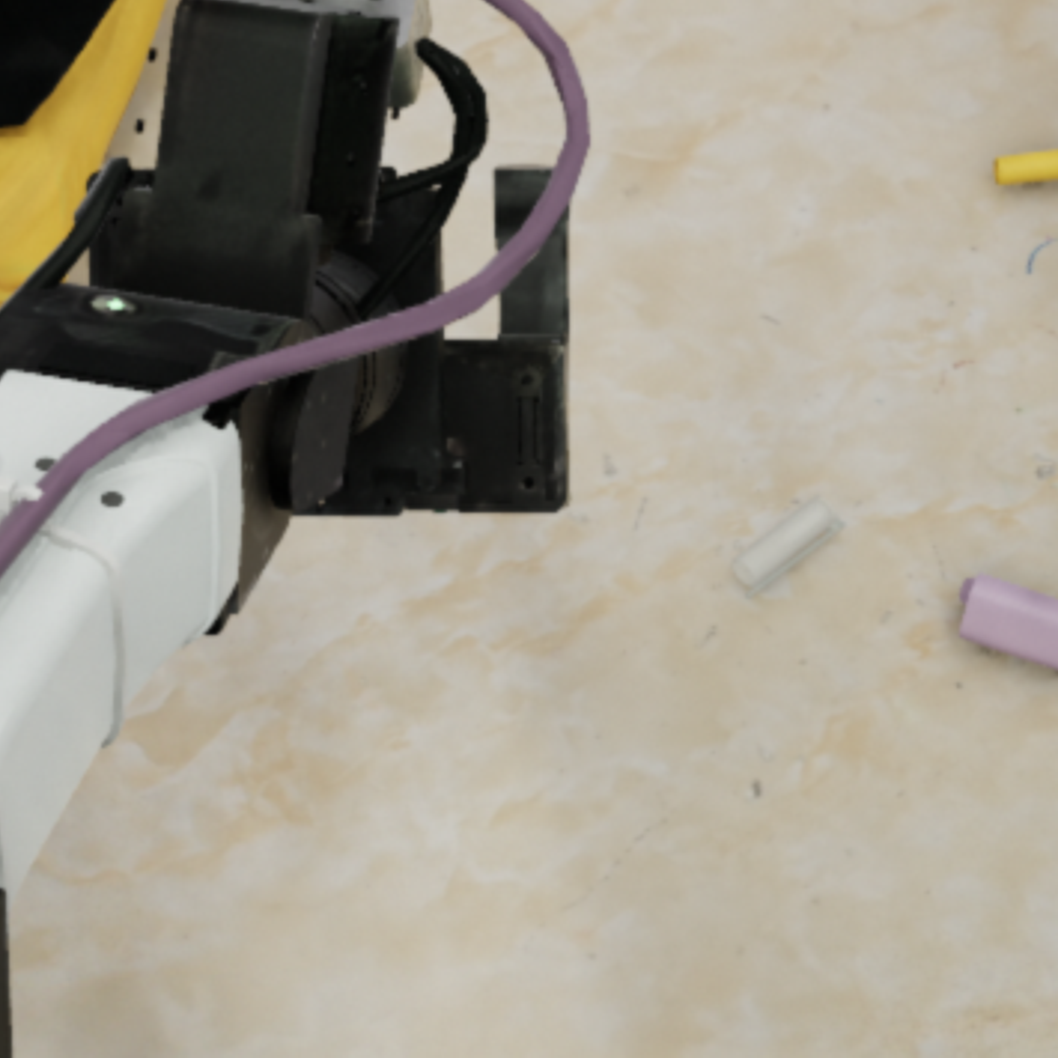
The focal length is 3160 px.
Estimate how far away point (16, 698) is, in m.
0.619
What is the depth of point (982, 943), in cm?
102.1
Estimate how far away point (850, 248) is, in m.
1.200
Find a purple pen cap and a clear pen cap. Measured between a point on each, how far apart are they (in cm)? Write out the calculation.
Purple pen cap: pixel (1050, 645), depth ≈ 106.9 cm
Clear pen cap: pixel (767, 549), depth ≈ 110.6 cm
Gap in the image plane ≈ 9.5 cm
Depth gap = 110.6 - 106.9 = 3.7 cm
Straight-line distance = √(gap in the image plane² + depth gap²) = √(9.5² + 3.7²) = 10.2 cm
